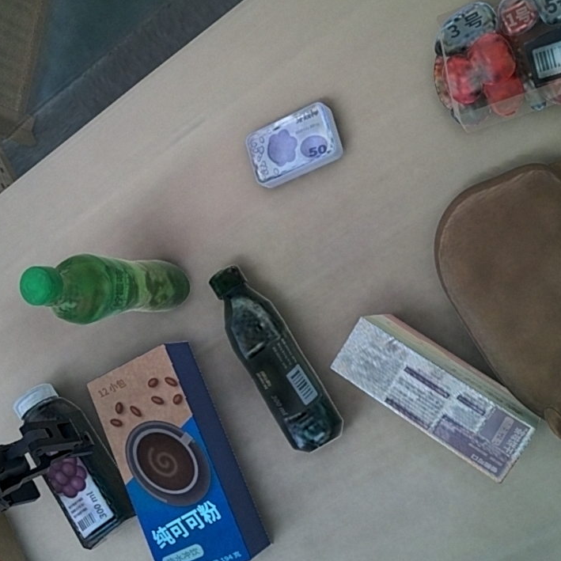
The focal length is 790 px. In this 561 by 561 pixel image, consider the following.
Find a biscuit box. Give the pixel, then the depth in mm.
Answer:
(412, 394), 588 mm

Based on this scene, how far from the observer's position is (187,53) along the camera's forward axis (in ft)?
2.53

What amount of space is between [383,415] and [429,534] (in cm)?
10.7

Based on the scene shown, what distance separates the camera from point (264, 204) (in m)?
0.74

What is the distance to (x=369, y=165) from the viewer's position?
2.306ft

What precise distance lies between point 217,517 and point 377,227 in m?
0.29

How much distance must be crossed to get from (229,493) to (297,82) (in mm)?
380

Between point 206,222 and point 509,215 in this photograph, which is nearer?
point 509,215

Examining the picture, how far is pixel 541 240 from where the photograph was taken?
0.57 meters

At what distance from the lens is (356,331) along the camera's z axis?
23.81 inches

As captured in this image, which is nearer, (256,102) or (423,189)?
(423,189)

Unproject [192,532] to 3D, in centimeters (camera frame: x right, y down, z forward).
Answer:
(-7.9, 22.7, 70.3)

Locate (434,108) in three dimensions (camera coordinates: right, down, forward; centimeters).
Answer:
(13.4, -15.0, 68.4)

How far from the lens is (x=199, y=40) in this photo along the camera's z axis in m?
0.77

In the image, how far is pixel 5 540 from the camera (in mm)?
814

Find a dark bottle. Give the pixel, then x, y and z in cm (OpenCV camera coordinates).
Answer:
(265, 346), at (-1.3, 5.6, 67.3)

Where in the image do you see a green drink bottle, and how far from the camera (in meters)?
(82, 302), 0.626 meters

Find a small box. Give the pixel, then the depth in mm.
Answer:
(299, 138), 703 mm

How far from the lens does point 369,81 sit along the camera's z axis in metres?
0.70

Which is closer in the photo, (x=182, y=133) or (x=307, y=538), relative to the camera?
(x=307, y=538)

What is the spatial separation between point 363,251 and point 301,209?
0.07 m
